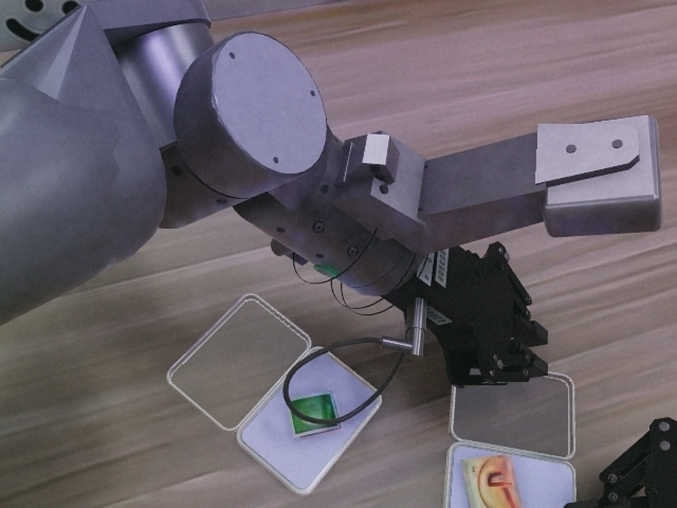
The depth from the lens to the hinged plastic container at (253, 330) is 48.6 centimeters.
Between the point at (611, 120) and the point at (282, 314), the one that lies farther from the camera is the point at (282, 314).
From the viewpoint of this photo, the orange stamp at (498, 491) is 44.2 centimeters away.
